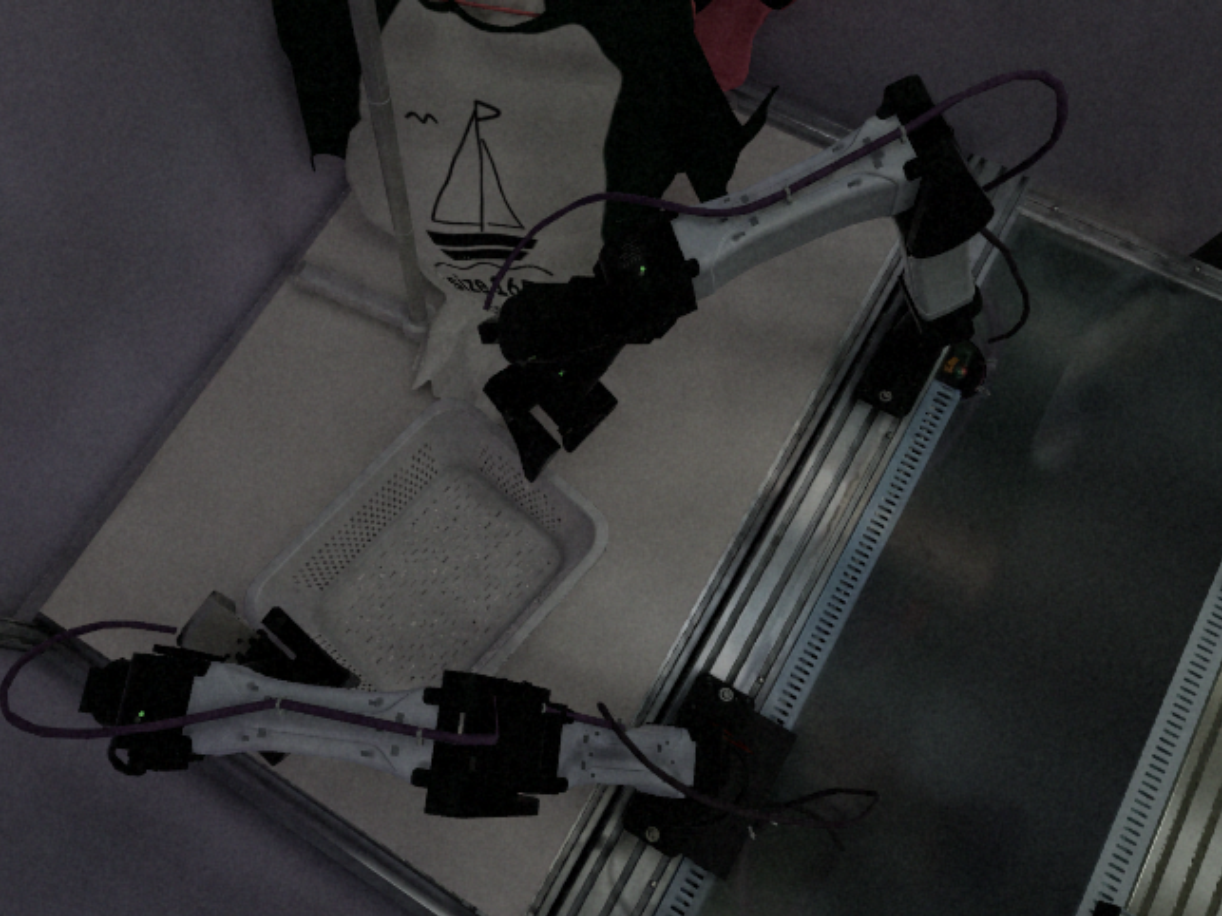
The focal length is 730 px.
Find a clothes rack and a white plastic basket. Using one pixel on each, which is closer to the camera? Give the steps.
Clothes rack: pixel (375, 76), depth ≈ 63.4 cm
White plastic basket: pixel (590, 538), depth ≈ 81.1 cm
Depths: 63.4 < 81.1
Closer: clothes rack
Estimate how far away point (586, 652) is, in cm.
87.5
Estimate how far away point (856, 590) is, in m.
0.874
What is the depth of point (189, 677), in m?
0.504
